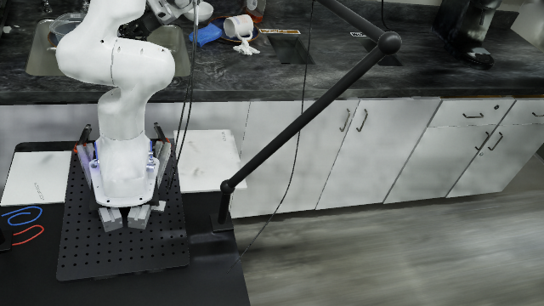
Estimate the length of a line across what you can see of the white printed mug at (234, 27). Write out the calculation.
Actual span ≈ 12.2 cm
Edge pixels: (223, 27), (253, 27)
Span in the image = 253 - 223 = 30 px
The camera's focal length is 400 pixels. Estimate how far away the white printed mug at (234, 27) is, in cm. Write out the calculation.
Distance from the camera = focal length * actual span / span in the image = 400 * 12.2 / 30 = 162.7 cm
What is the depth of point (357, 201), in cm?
215.1
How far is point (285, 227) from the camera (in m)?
2.11
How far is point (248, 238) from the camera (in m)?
2.02
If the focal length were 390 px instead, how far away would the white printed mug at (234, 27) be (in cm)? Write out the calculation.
Distance from the camera = focal length * actual span / span in the image = 390 * 12.2 / 30 = 158.6 cm
